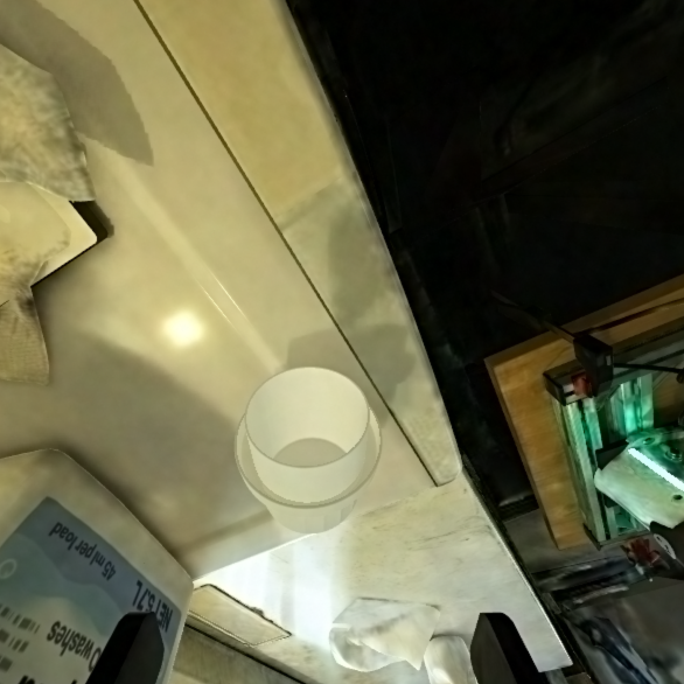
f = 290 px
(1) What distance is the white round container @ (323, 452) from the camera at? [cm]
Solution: 18.6 centimeters
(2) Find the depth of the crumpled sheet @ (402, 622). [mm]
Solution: 518 millimeters
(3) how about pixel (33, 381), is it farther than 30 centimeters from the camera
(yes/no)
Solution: no
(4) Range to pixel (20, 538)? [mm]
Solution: 141 millimeters
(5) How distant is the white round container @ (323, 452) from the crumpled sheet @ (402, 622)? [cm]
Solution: 53.5 centimeters
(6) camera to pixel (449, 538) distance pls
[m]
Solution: 0.420 meters
